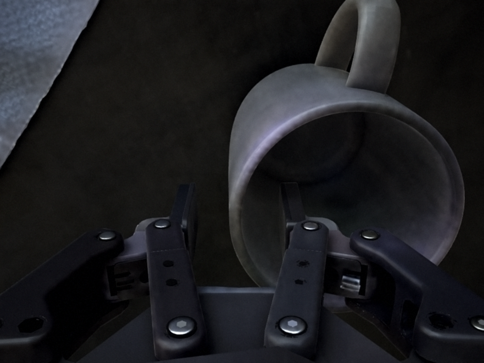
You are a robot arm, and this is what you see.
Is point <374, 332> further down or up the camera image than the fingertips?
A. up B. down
B
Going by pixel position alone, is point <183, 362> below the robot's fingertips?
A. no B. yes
B
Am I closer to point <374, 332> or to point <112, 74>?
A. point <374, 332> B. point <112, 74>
B
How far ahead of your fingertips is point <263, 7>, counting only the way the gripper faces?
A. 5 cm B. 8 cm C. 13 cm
B
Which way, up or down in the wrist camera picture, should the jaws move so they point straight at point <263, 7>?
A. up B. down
A
